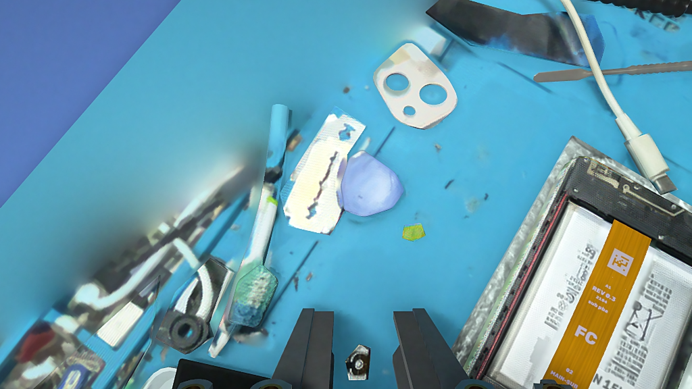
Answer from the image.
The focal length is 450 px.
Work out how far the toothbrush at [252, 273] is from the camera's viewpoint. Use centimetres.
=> Close to 18.3 cm.
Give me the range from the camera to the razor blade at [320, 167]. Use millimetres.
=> Looks like 204 mm.
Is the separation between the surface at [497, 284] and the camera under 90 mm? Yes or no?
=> no
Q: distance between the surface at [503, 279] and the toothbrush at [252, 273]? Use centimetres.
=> I'd say 10.4 cm.
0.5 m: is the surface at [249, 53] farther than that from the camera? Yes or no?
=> no
